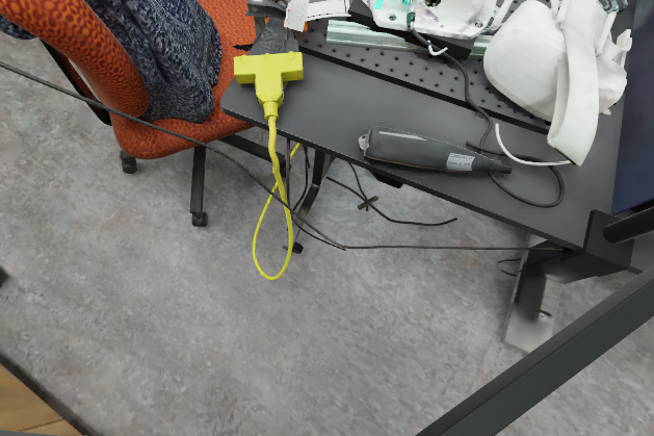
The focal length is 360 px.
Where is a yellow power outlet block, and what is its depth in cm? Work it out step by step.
Location: (263, 74)
Endpoints: (267, 53), (272, 116)
Size in the image = √((272 - 267)² + (116 - 53)²) = 63 px
True size ≈ 10.3 cm
Depth = focal length × true size / size in the image = 360 × 10.3 / 63 = 58.9 cm
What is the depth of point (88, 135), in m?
1.449
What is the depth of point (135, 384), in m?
1.157
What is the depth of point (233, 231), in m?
1.321
